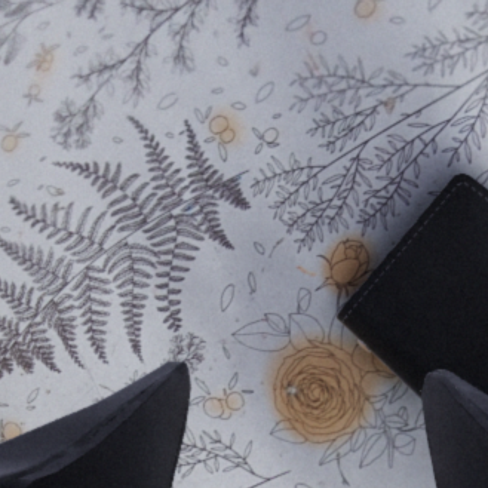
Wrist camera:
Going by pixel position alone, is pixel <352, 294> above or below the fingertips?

above

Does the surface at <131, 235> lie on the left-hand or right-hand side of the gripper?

left

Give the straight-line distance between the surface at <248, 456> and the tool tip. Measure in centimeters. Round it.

~13 cm

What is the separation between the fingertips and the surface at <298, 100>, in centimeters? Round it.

~14 cm

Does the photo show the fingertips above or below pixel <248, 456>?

above

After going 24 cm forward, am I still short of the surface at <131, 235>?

no

